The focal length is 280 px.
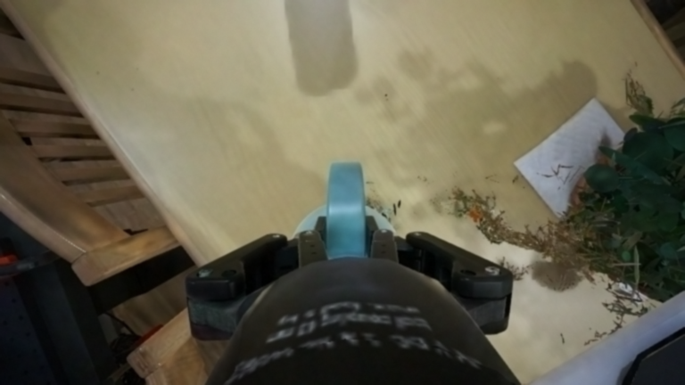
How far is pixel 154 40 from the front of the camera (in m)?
0.410

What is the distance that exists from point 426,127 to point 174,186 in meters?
0.392

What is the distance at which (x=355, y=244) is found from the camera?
0.180m

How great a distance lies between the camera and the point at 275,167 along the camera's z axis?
1.364ft

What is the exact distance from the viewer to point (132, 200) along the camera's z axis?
118.6cm

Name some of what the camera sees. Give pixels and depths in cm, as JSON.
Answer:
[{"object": "dining chair", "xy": [20, 168], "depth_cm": 35.1}, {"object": "plant", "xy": [645, 201], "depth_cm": 19.6}, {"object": "green foliage", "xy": [599, 172], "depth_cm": 22.2}]

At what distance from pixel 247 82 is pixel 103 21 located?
23.4 cm

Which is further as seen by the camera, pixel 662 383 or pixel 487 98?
pixel 487 98

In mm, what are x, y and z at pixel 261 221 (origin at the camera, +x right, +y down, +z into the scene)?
(-124, 44, 422)

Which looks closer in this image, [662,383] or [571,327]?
[662,383]

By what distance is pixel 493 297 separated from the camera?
110mm

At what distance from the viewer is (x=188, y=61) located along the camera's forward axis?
410 mm

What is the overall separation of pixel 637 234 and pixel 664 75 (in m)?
0.327

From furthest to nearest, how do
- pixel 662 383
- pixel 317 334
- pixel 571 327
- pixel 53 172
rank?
pixel 571 327, pixel 53 172, pixel 317 334, pixel 662 383

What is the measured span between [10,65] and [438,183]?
71.07 inches

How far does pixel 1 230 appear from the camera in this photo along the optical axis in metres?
0.387

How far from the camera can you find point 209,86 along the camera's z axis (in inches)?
16.21

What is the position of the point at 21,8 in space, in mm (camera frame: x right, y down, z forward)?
(-482, -277, 414)
